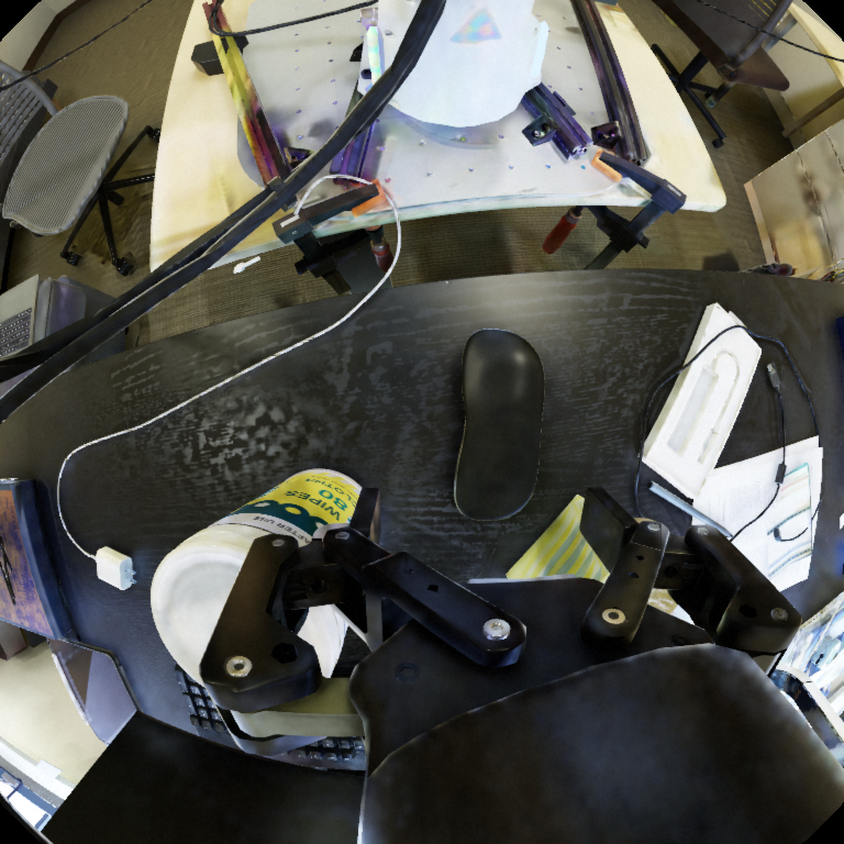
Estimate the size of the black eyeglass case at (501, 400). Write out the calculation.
Actual size ≈ 16.4 cm
Opposite edges: (494, 520), (506, 330)
Size in the image = √((506 − 494)² + (520 − 330)²) = 190 px
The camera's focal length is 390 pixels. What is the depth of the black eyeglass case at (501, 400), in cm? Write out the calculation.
Depth = focal length × actual size ÷ size in the image = 390 × 16.4 ÷ 190 = 33.7 cm
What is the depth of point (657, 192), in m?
0.303
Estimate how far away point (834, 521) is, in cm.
37.9
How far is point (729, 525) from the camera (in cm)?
37.0
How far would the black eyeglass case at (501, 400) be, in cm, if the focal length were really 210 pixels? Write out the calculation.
Depth = focal length × actual size ÷ size in the image = 210 × 16.4 ÷ 190 = 18.1 cm
